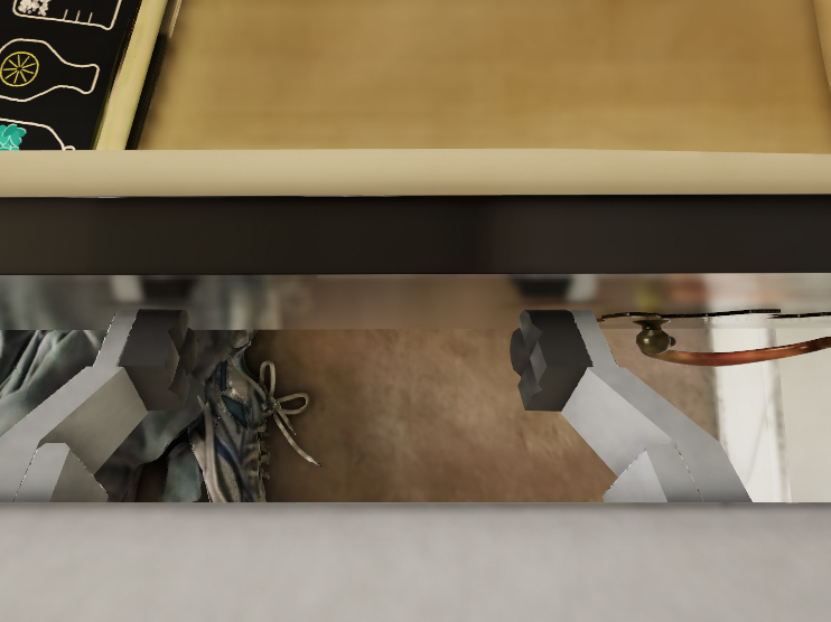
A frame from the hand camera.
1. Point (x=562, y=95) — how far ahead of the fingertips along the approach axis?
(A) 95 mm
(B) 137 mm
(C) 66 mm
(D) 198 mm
B
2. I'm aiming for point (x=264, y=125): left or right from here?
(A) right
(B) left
B
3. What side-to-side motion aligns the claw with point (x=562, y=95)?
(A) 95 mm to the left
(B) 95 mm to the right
B
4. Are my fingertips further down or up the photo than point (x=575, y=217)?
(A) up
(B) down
B
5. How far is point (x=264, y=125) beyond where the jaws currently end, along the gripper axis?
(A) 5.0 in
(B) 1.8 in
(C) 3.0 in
A
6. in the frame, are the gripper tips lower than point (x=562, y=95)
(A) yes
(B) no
A
